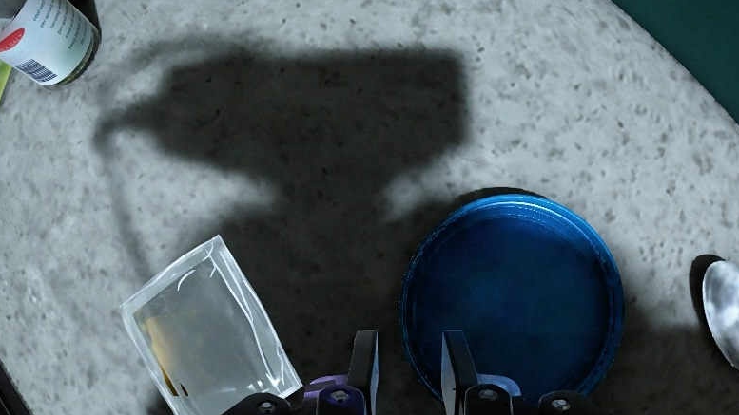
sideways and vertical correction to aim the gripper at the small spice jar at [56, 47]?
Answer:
left: 7 inches / up: 5 inches
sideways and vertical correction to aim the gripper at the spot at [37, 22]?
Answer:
left: 7 inches / up: 5 inches
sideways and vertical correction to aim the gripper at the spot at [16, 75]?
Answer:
left: 10 inches / up: 5 inches
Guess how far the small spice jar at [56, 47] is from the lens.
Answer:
about 7 inches
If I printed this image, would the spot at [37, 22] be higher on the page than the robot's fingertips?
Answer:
yes
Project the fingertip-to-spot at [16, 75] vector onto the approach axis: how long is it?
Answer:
about 4 inches
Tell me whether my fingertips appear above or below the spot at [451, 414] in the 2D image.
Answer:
above
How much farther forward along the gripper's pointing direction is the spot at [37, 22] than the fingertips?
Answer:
about 2 inches
